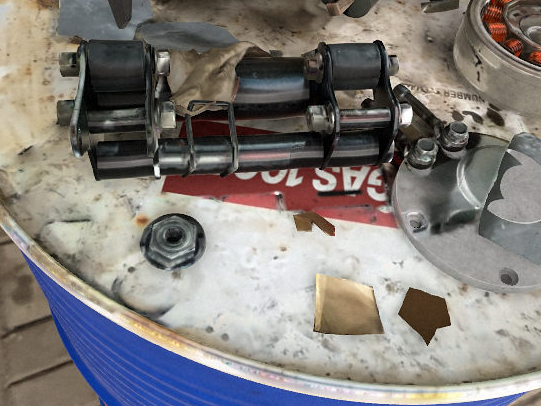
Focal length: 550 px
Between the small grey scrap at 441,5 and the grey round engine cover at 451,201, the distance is 215 mm.
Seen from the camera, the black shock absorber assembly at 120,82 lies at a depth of 305 mm.
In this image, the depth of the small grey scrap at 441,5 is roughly 468 mm.
